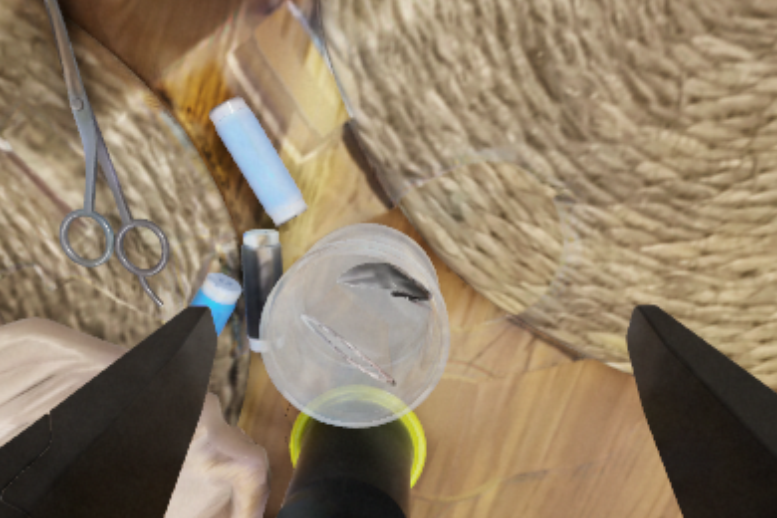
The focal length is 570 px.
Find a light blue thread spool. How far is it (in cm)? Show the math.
Location: (269, 192)
Opposite edges: (223, 102), (292, 218)
Size in the image = √((292 − 223)² + (218 − 102)²) = 135 px
Actual size ≈ 5.5 cm
Depth = focal length × actual size / size in the image = 570 × 5.5 / 135 = 23.2 cm
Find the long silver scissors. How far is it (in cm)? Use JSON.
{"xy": [94, 150], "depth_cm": 24.3}
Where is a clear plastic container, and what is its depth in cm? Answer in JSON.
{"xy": [365, 325], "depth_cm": 23.6}
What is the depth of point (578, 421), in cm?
27.5
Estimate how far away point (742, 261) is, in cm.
25.5
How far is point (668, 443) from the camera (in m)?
0.103
